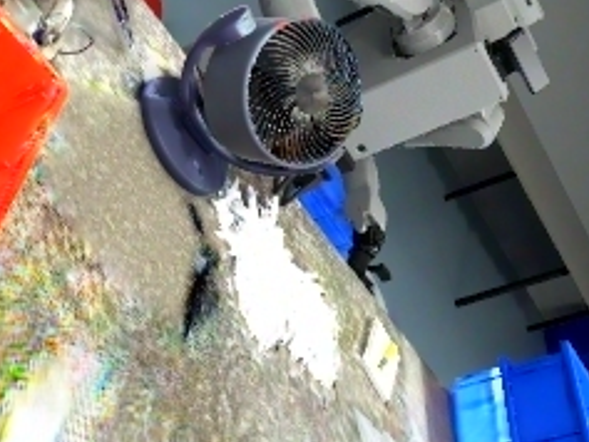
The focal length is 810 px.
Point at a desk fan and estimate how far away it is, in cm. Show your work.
Position in the image: (177, 115)
Edges: (141, 118), (359, 71)
Span in pixels = sqrt((359 - 141)**2 + (118 - 71)**2) = 223 px
Physical span ~ 31.7 cm
Distance = focal length * physical span / span in pixels = 810 * 31.7 / 223 = 115.1 cm
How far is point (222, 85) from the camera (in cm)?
109.5
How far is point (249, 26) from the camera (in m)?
1.083
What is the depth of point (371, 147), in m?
2.097
